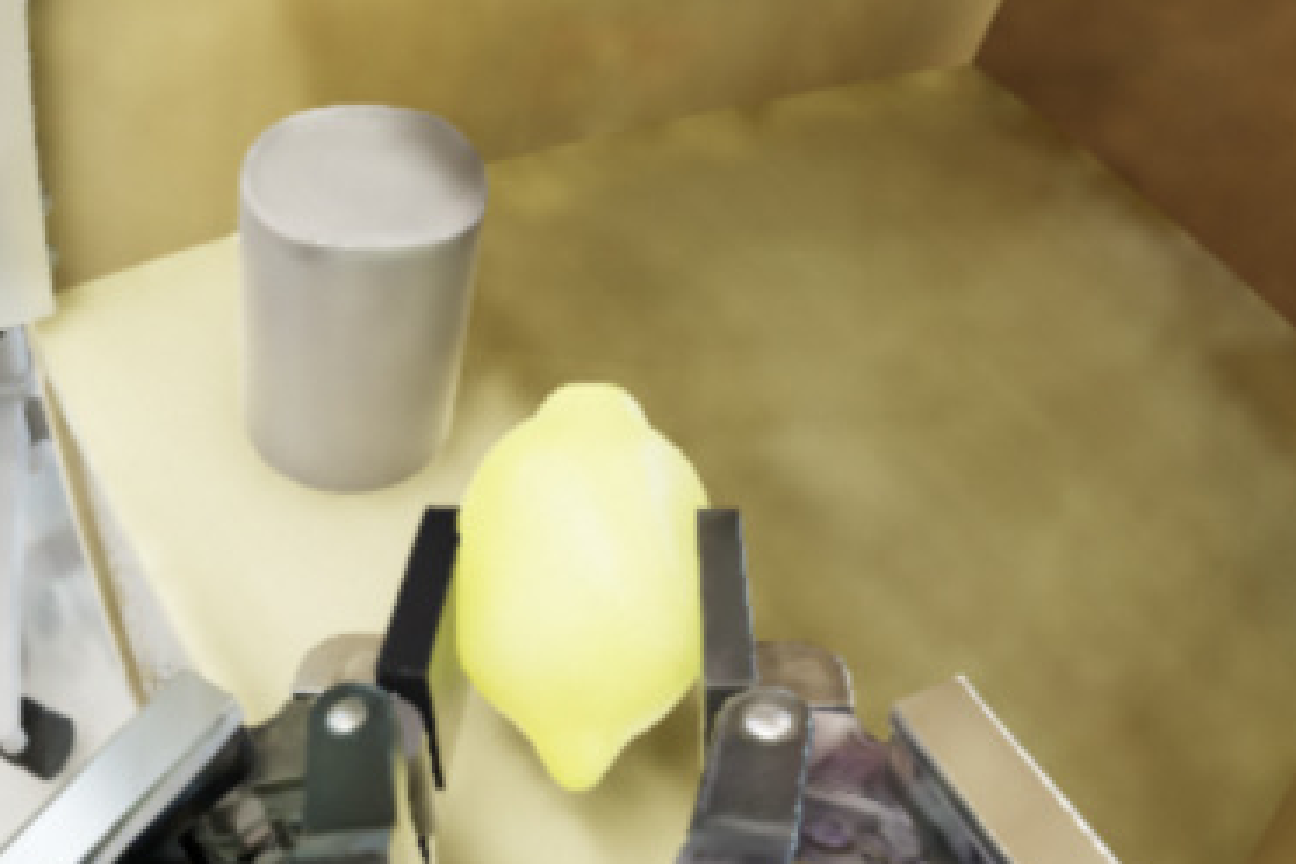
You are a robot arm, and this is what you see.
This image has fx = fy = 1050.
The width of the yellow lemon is 0.043 m.
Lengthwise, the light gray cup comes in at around 0.073 m.
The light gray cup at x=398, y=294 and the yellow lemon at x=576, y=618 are 0.064 m apart.
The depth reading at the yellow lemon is 0.131 m.
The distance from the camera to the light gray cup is 0.163 m.
